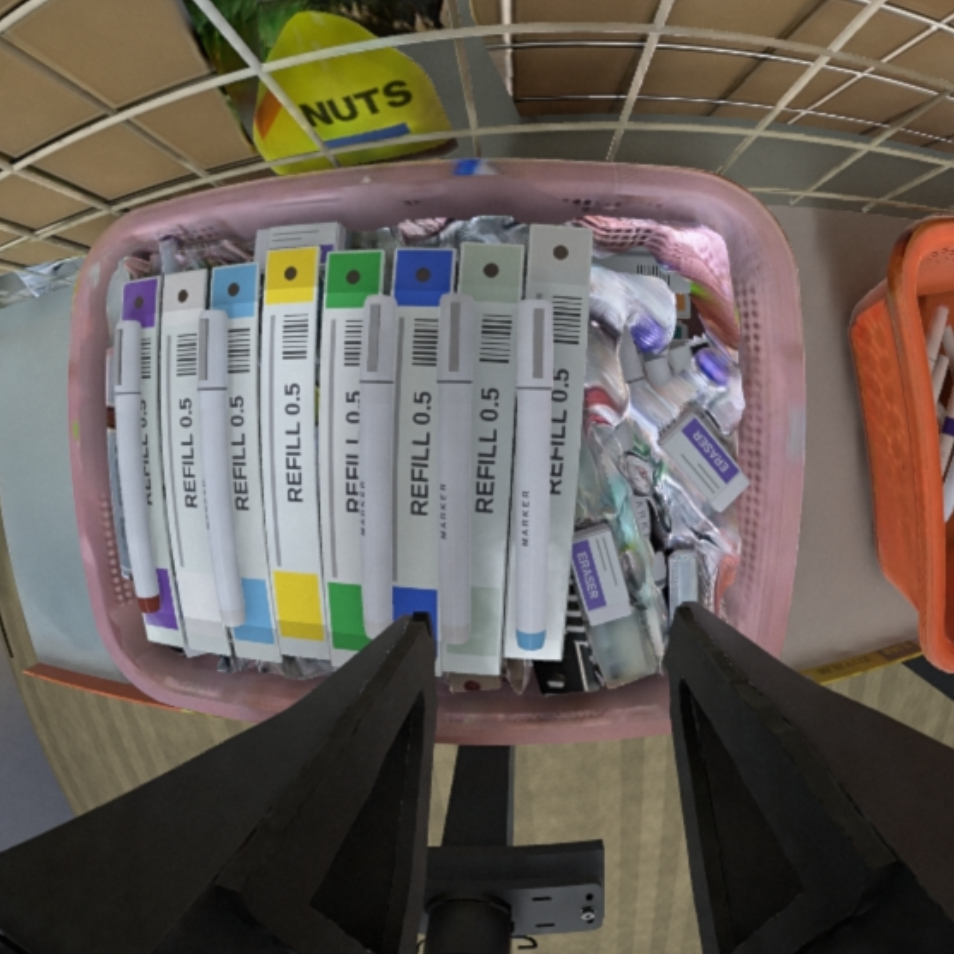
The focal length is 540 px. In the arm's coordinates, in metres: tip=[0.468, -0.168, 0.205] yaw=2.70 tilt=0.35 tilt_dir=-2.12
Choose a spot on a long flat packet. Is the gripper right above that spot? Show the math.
Long flat packet: at (285, 495)
Where the gripper would land: (535, 509)
Error right in the picture: about -0.108 m
Error up in the picture: about 0.006 m
Picture right, in the arm's axes = (cos(yaw), sin(yaw)) = (cos(2.70), sin(2.70)) = (-0.904, 0.427)
Picture up, in the arm's axes = (-sin(yaw), cos(yaw)) = (-0.427, -0.904)
Move = error right * picture right + error up * picture up = -0.108 * (-0.904, 0.427) + 0.006 * (-0.427, -0.904) = (0.095, -0.052) m
Goal = tip + move = (0.468, -0.168) + (0.095, -0.052) = (0.563, -0.220) m
Length of the move = sqrt(0.095^2 + (-0.052)^2) = 0.108 m
Lined up (within 0.02 m)? 0.108 >= 0.02, so no
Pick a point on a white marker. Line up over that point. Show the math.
White marker: at (456, 593)
Where the gripper would land: (535, 509)
Error right in the picture: about -0.033 m
Error up in the picture: about -0.033 m
Picture right, in the arm's axes = (cos(yaw), sin(yaw)) = (cos(2.70), sin(2.70)) = (-0.904, 0.427)
Picture up, in the arm's axes = (-sin(yaw), cos(yaw)) = (-0.427, -0.904)
Move = error right * picture right + error up * picture up = -0.033 * (-0.904, 0.427) + (-0.033) * (-0.427, -0.904) = (0.044, 0.016) m
Goal = tip + move = (0.468, -0.168) + (0.044, 0.016) = (0.512, -0.152) m
Length of the move = sqrt(0.044^2 + 0.016^2) = 0.047 m
Lined up already (within 0.02 m)? 0.047 >= 0.02, so no
